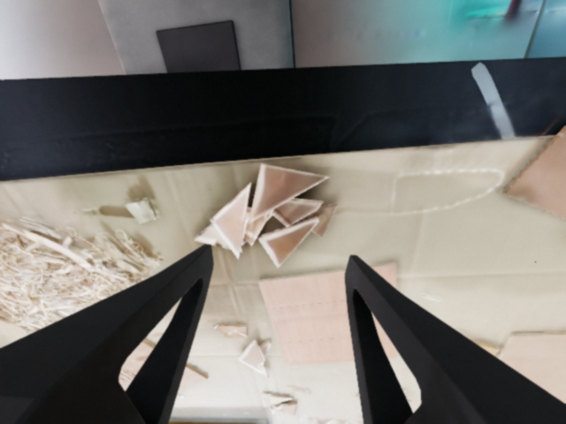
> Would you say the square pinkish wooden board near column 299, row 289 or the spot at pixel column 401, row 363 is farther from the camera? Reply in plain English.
Out of the square pinkish wooden board near column 299, row 289 and the spot at pixel column 401, row 363, the one further from the camera is the spot at pixel column 401, row 363.
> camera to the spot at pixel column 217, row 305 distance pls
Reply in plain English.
In camera coordinates, the spot at pixel column 217, row 305 has a depth of 242 millimetres.
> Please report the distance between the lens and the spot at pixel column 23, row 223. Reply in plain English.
The camera sees the spot at pixel column 23, row 223 at a depth of 203 millimetres.
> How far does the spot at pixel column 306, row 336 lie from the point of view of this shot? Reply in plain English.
Relative to the camera, the spot at pixel column 306, row 336 sits at a depth of 254 millimetres.
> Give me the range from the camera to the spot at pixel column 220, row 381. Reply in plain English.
The spot at pixel column 220, row 381 is at a depth of 316 millimetres.
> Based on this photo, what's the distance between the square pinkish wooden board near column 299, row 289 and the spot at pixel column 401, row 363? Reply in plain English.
The actual distance between the square pinkish wooden board near column 299, row 289 and the spot at pixel column 401, row 363 is close to 169 millimetres.
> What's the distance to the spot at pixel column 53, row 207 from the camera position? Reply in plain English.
The depth at the spot at pixel column 53, row 207 is 193 millimetres.
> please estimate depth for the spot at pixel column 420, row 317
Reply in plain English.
Looking through the camera, the spot at pixel column 420, row 317 is about 65 millimetres away.
